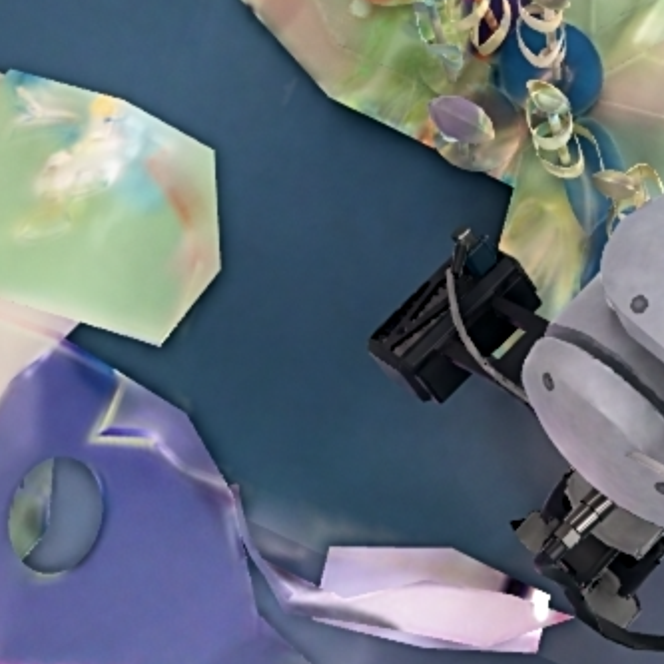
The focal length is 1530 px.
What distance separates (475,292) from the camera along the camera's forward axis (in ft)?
2.06

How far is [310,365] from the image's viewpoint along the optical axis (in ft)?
2.49

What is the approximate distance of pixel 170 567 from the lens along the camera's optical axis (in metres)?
0.75

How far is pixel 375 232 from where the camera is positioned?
767mm

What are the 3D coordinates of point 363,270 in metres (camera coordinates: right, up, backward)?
(0.016, 0.031, -0.764)

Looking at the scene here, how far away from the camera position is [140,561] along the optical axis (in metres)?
0.75

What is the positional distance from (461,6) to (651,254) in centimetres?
37.2

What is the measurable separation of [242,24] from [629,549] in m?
0.36

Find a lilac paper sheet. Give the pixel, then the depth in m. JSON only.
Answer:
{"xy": [391, 587], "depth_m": 0.731}

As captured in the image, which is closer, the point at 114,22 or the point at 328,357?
the point at 328,357

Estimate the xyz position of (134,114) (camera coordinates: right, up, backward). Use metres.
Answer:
(-0.104, 0.114, -0.798)

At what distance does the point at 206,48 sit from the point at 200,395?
0.606 ft

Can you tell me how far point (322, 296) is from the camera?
30.15 inches

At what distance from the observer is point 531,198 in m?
0.75

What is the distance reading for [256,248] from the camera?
77.7cm

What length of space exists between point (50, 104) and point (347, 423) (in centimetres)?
23.5
